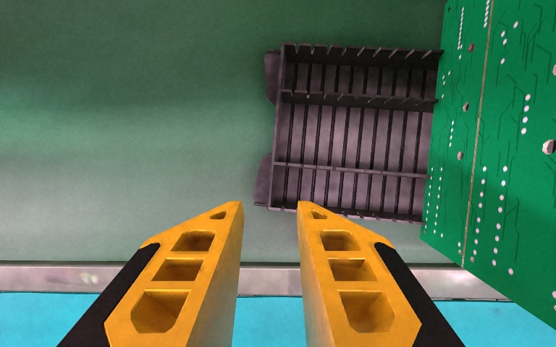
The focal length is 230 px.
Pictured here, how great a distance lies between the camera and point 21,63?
24.8cm

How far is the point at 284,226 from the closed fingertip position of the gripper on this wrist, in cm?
13.5

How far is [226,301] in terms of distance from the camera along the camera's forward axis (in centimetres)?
7.7

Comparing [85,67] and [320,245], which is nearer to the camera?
[320,245]

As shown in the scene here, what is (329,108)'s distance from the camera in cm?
21.7

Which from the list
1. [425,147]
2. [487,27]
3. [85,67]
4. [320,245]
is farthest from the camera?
[85,67]

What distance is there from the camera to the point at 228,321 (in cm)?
8.1

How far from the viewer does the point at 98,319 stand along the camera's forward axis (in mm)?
50

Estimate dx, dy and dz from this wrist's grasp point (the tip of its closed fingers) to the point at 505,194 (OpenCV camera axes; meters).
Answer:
(0.111, -0.005, 0.008)

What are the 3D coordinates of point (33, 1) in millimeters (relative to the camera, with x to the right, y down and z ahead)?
(-256, -180, 245)

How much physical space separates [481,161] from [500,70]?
0.048 metres

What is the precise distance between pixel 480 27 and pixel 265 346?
0.301m

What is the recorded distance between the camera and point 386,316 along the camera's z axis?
2.18 inches

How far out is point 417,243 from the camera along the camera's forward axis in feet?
0.729

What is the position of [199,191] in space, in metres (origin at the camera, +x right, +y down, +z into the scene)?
(-0.080, 0.018, 0.237)

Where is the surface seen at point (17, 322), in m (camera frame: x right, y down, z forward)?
(-0.272, 0.155, 0.244)

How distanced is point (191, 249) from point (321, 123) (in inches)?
6.66

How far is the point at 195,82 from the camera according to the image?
0.234 m

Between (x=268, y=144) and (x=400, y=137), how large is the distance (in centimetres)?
12.2

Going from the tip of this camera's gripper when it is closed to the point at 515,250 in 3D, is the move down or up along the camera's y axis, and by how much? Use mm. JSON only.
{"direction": "down", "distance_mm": 19}

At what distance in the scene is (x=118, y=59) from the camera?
0.240 meters

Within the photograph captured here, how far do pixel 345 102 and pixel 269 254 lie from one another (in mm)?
161

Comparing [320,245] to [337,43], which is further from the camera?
[337,43]

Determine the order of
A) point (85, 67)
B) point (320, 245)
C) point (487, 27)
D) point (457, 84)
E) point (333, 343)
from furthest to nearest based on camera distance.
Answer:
1. point (85, 67)
2. point (457, 84)
3. point (487, 27)
4. point (320, 245)
5. point (333, 343)

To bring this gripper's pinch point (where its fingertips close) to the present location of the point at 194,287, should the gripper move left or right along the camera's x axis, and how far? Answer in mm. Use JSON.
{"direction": "left", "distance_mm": 17}

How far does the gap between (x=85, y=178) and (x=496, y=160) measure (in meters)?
0.338

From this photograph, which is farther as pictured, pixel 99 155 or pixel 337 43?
pixel 99 155
